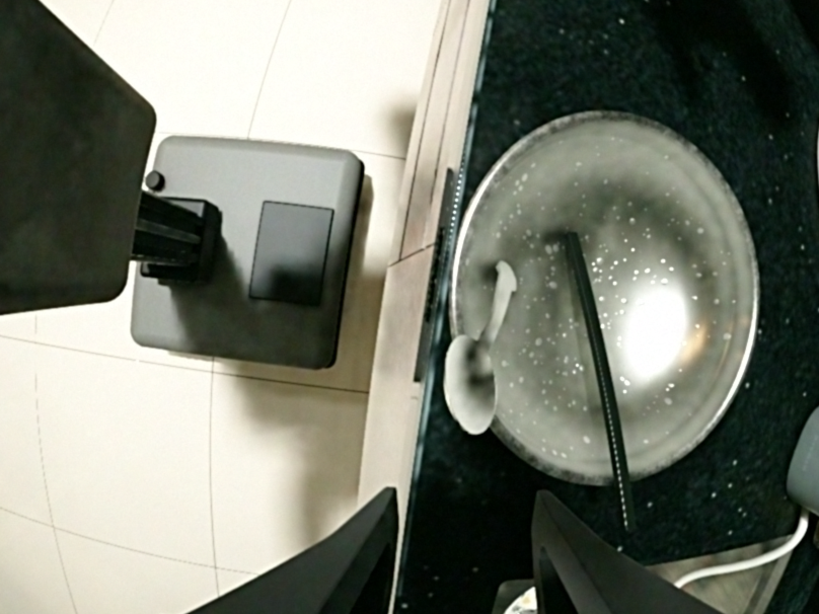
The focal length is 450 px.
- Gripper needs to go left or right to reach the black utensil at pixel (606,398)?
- Right.
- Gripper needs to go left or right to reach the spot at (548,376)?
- Right.
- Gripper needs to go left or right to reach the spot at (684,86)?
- Right.
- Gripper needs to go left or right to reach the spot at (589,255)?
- Right.
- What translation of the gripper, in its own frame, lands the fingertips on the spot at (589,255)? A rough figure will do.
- 7 cm to the right; 4 cm up; 17 cm forward.
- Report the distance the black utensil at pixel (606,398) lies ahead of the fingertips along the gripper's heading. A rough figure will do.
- Around 10 cm.
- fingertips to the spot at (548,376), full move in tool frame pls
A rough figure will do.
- 5 cm to the right; 3 cm down; 14 cm forward.
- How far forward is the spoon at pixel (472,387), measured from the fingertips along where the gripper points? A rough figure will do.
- Around 7 cm.
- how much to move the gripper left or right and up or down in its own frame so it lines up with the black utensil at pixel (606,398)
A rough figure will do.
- 7 cm to the right; 2 cm down.
